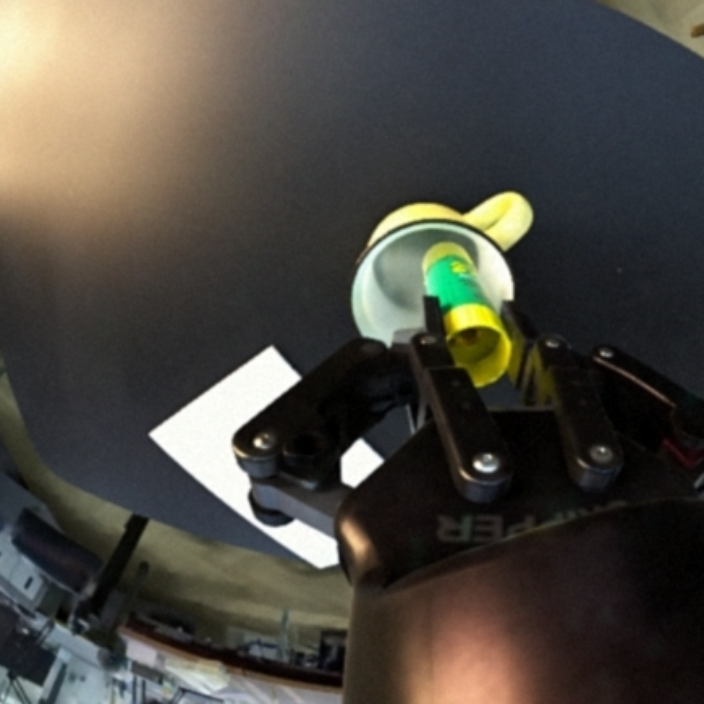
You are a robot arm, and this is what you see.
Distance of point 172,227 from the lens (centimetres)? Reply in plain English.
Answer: About 30cm.
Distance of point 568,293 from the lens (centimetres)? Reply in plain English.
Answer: About 29cm.
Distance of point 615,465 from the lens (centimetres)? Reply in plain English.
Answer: About 7cm.
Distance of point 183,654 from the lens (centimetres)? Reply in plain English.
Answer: About 77cm.
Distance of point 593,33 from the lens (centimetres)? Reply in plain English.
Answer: About 18cm.
